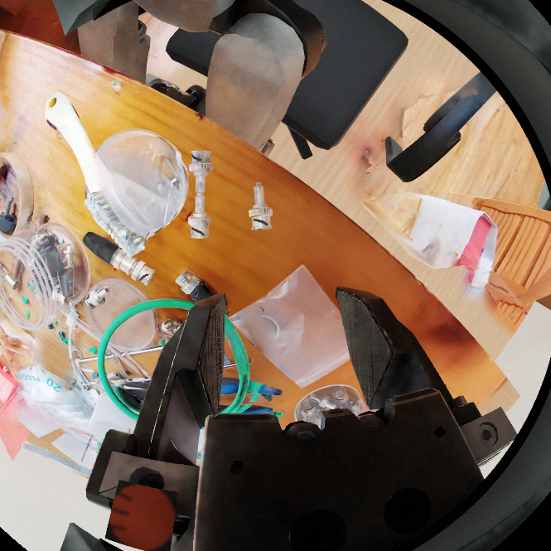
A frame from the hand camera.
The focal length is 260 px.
Give me the depth of the spot at column 142, row 55. Use a full sentence. The distance between the camera and the spot at column 142, row 55 comes out to 0.250 meters.
quick check: the white handled brush near column 108, row 199 or the clear zip bag near column 294, row 344 closer to cam? Use a full sentence. Looking at the white handled brush near column 108, row 199 and the clear zip bag near column 294, row 344, the camera sits closer to the white handled brush.
How far are the white cable tie near column 70, row 316 and the white handled brush near column 108, row 199 from each other? Use a full sentence. The white cable tie near column 70, row 316 and the white handled brush near column 108, row 199 are 0.123 meters apart.
What distance separates the spot at column 285, row 286 from the clear zip bag near column 294, row 344? Use a full sentence. distance from the spot at column 285, row 286 to the clear zip bag near column 294, row 344 is roughly 0.052 meters
What's the depth to the spot at column 199, row 450? Use a full sentence. The distance between the lens and the spot at column 199, row 450 is 0.226 meters.
depth check: the spot at column 425, row 485 beyond the spot at column 285, row 286? (Y/N) N.
In terms of depth, which comes first from the camera: the white cable tie near column 70, row 316 or the spot at column 271, row 468? Use a full sentence. Between the white cable tie near column 70, row 316 and the spot at column 271, row 468, the one closer to the camera is the spot at column 271, row 468.
